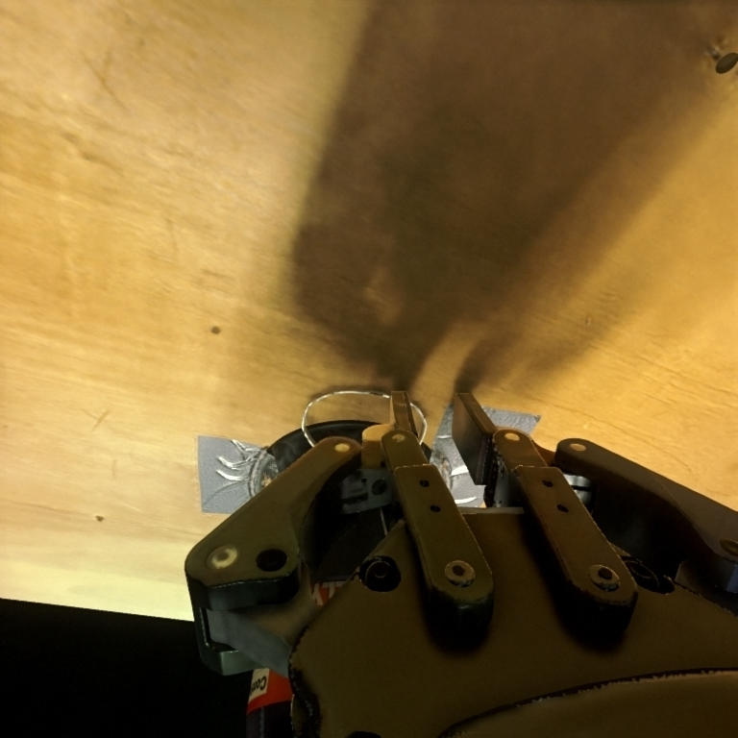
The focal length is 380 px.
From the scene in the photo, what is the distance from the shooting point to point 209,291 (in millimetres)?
142

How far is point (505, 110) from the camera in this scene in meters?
0.109

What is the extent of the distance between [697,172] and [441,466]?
155 mm

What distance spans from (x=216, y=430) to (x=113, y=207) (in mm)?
105

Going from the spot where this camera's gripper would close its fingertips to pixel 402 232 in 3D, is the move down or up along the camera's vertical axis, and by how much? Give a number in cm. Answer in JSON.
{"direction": "up", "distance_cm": 6.6}

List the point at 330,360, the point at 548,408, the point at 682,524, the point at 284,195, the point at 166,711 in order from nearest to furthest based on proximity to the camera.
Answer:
the point at 682,524
the point at 284,195
the point at 330,360
the point at 548,408
the point at 166,711

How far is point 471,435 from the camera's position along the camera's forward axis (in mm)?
143

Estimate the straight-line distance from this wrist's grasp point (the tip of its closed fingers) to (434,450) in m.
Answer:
0.037

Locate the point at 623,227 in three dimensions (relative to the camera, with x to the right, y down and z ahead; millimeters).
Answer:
(87, -49, 131)

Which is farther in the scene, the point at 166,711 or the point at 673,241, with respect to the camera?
the point at 166,711

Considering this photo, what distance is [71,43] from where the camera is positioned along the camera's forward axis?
0.323 feet

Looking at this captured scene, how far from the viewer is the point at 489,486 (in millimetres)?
129

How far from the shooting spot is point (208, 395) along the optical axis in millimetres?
174

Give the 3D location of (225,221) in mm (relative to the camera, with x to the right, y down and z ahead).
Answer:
(-48, -49, 127)

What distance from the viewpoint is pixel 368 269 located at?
0.453 feet

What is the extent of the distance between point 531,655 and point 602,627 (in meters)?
0.014

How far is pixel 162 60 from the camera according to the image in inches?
3.97

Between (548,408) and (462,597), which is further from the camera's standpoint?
(548,408)

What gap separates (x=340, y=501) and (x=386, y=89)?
0.395 ft

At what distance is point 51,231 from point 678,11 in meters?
0.193

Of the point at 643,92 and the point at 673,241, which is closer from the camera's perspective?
the point at 643,92

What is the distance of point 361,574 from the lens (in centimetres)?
8.0

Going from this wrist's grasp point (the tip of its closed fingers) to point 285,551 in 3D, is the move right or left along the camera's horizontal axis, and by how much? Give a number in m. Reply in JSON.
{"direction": "left", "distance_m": 0.043}

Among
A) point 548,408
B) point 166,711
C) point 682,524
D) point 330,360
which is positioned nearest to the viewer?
point 682,524

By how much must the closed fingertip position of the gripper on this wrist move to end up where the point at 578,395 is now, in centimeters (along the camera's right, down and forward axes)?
(7.2, -0.7, 1.0)

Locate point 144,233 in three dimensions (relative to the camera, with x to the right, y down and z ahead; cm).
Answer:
(-7.6, -4.6, 12.9)

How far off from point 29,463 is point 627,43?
11.78 inches
